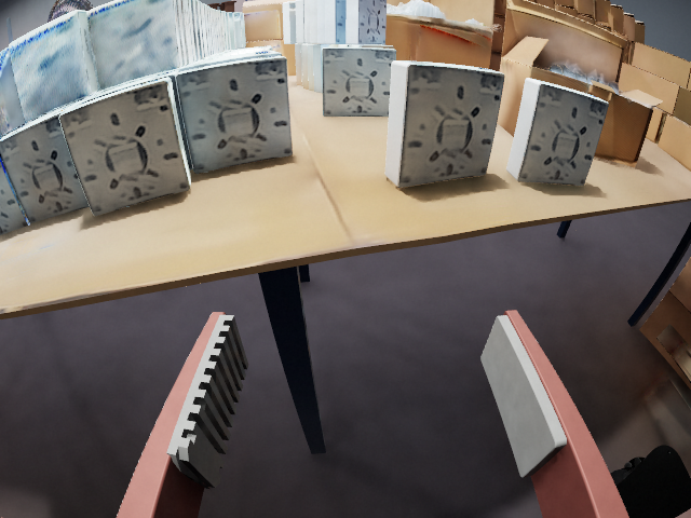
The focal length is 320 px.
1. Checking: how far is the spot at (x=109, y=43) from my camera right now? Don't use digits.
one hundred ninety-two millimetres
2. Find the depth of the spot at (x=92, y=28). Don't use digits.
one hundred seventy-four millimetres
3. Find the distance between the spot at (x=85, y=141) and the camera. Don't use digits.
one hundred sixty-one millimetres
4. Could you figure out which of the spot at (x=136, y=194) and the spot at (x=679, y=201) is farther away?
the spot at (x=679, y=201)
5. Distance of the spot at (x=679, y=201) relative to the spot at (x=136, y=194)? Don't use digits.
six hundred thirteen millimetres
6. Measure the straight-line distance from the spot at (x=378, y=158) to the spot at (x=85, y=141). Don't use digits.
two hundred thirty-one millimetres
7. From this vantage point, how far off is the spot at (x=378, y=158)? Don't use digits.
two hundred fifty-nine millimetres
8. How long would a straight line from the spot at (x=109, y=43) to the spot at (x=92, y=28) be? Don't use digits.
twenty-seven millimetres
